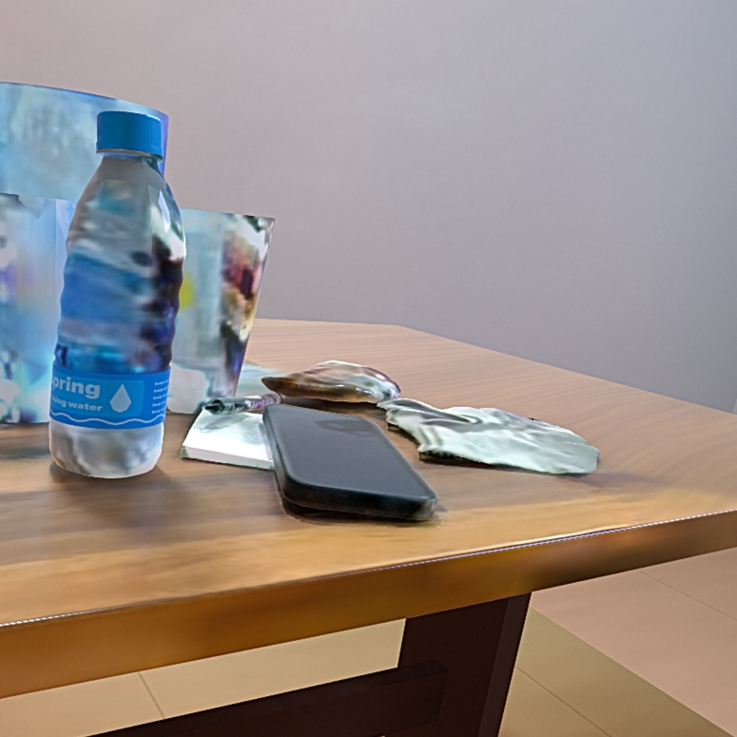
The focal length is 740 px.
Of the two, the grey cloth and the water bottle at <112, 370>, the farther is the grey cloth.
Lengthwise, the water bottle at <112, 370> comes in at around 6 inches.
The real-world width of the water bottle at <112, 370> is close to 2 inches.
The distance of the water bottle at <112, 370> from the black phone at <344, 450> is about 6 inches.
